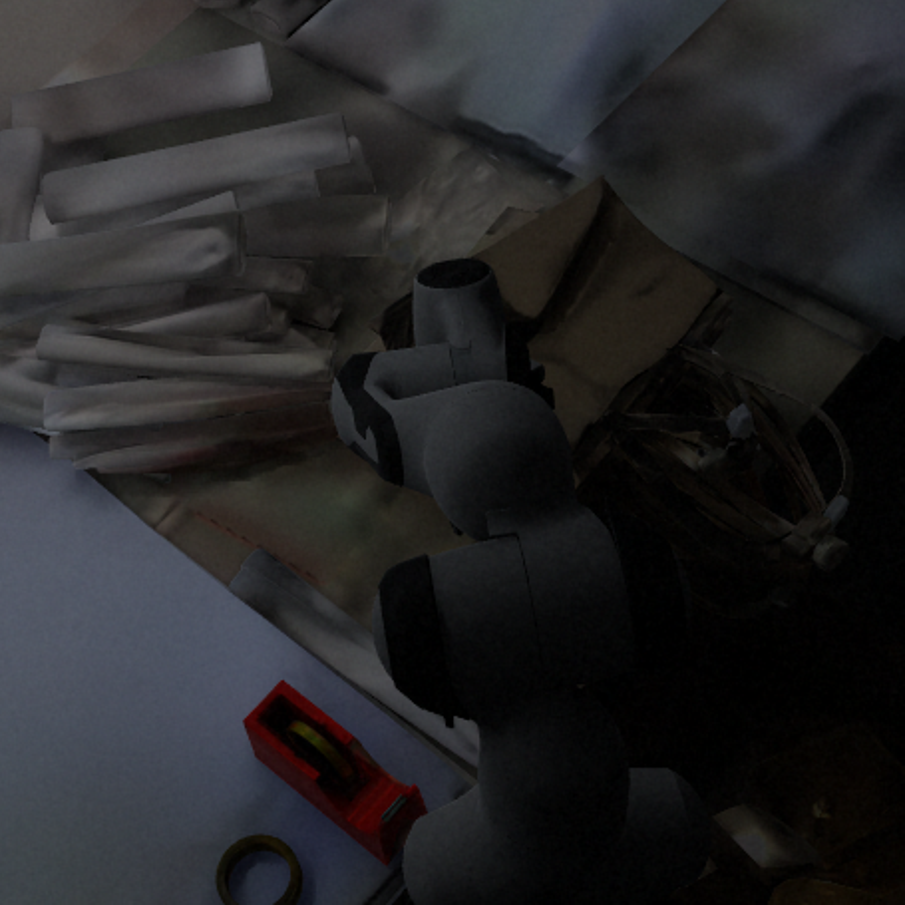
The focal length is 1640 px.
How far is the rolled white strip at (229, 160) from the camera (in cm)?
211.8
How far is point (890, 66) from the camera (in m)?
2.180
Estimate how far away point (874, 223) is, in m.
2.071
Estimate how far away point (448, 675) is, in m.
1.107
